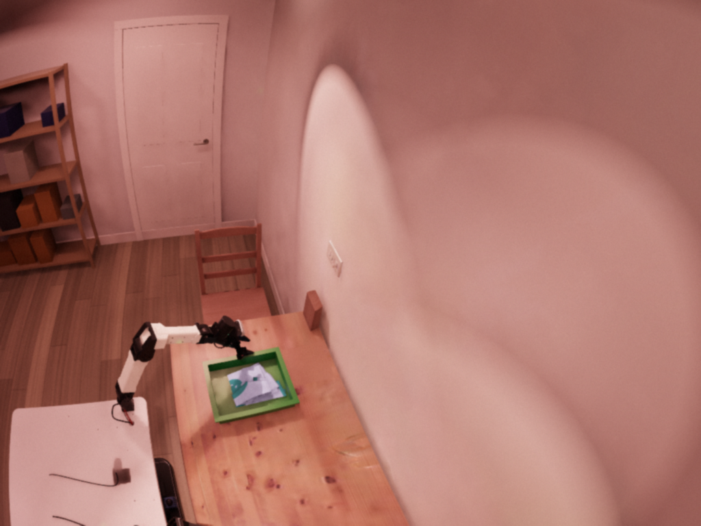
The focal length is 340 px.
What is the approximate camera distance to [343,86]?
118.4 centimetres

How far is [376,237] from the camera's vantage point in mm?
1093

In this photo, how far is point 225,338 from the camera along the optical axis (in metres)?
1.265

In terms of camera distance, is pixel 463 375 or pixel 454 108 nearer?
pixel 454 108

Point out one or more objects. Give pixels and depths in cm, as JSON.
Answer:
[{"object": "green container", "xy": [274, 361], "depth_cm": 149.8}, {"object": "wooden block", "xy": [313, 304], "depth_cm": 160.8}, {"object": "chair", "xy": [243, 305], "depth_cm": 209.9}]

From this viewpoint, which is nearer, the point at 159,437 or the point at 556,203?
the point at 556,203

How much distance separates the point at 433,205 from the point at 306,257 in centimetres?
113.2

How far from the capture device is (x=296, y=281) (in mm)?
2093

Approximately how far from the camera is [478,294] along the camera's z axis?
70.1 centimetres

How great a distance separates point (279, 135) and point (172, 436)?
2062mm

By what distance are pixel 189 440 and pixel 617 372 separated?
138.4cm

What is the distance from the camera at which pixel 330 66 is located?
1267 millimetres

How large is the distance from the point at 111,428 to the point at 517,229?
1.541 metres

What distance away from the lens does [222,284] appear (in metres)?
2.780

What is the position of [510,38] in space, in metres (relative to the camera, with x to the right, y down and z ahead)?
(0.303, -0.425, 0.502)

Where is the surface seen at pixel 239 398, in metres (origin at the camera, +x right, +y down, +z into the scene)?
(-0.460, 0.562, 1.297)

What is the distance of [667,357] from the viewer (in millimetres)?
323

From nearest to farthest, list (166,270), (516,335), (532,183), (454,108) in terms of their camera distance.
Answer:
(532,183) → (516,335) → (454,108) → (166,270)
